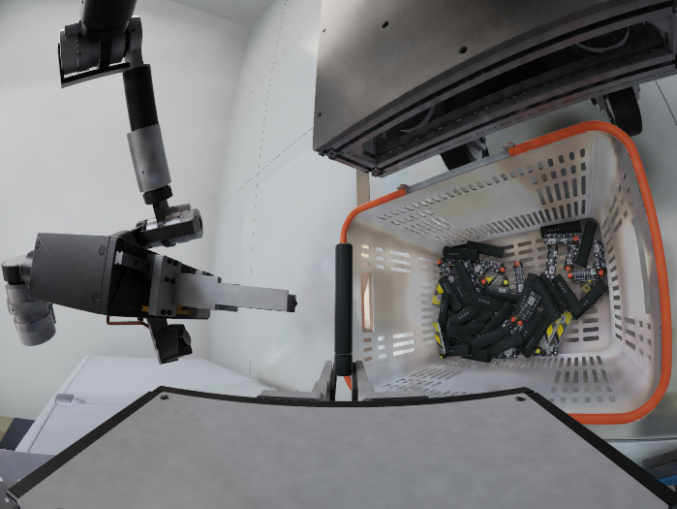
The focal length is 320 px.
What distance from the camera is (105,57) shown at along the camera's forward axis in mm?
353

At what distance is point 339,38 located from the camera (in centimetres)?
43.3

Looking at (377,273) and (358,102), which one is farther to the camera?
(377,273)

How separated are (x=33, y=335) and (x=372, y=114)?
458mm

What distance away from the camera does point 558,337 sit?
44.2 cm

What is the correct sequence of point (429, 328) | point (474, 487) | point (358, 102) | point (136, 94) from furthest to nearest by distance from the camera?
point (429, 328) → point (136, 94) → point (358, 102) → point (474, 487)

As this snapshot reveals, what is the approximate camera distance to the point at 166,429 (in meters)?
0.077

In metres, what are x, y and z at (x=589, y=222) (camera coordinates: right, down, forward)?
(0.428, -0.058, 0.422)

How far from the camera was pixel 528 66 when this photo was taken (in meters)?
0.311

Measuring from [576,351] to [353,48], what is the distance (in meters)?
0.606

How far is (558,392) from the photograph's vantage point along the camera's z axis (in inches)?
12.16

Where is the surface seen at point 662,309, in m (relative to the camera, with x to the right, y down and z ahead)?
(0.311, 0.050, 0.186)

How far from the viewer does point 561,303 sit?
434mm

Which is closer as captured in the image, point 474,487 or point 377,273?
point 474,487

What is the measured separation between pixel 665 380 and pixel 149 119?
794 millimetres

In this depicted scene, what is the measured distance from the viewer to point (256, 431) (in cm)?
8.2

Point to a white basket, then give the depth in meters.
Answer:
(402,300), 0.608 meters

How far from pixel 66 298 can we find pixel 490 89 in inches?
19.48
